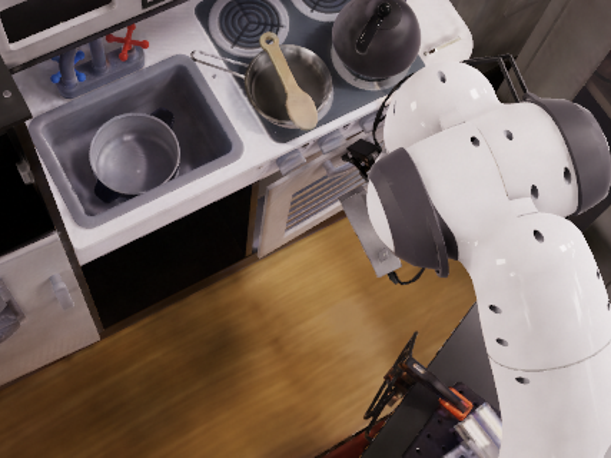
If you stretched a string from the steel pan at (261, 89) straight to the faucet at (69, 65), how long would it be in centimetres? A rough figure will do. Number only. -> 29
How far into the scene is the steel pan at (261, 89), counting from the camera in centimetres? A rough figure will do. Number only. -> 141
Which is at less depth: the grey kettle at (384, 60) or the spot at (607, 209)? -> grey kettle at (384, 60)
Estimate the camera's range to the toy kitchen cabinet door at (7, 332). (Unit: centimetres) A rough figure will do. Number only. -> 141
